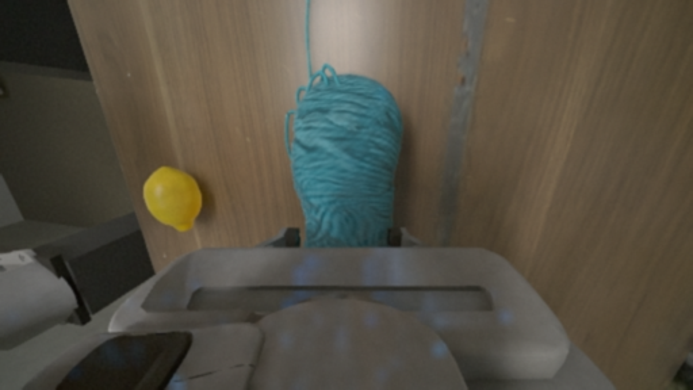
please estimate depth for the teal yarn at [349, 157]
Options: 26 cm | 16 cm
Answer:
16 cm
What depth would a depth sensor at the camera report for the point at [121, 71]?
Options: 9 cm | 13 cm | 20 cm | 30 cm
Answer:
30 cm
From this vantage point, how far off is the toy lemon at [183, 205]?
Options: 88 cm | 29 cm | 51 cm | 152 cm
Answer:
29 cm
Distance between the teal yarn at [349, 157] and the toy lemon at [183, 205] please
Options: 46 cm | 25 cm
Answer:
25 cm
dist the point at [294, 2] to the point at [121, 71]?
Options: 88 cm | 47 cm | 25 cm | 13 cm
Answer:
25 cm
For this image, determine the depth of the point at [294, 2].
Options: 10 cm | 15 cm | 23 cm | 6 cm
Answer:
23 cm
what's the real distance the point at [428, 2] to the point at [635, 122]
Options: 41 cm | 21 cm | 80 cm | 155 cm
Answer:
21 cm
I'd like to know how much farther the point at [428, 2] is than the point at [244, 343] from where the camera is.
Options: 15 cm | 9 cm | 25 cm
Answer:
15 cm
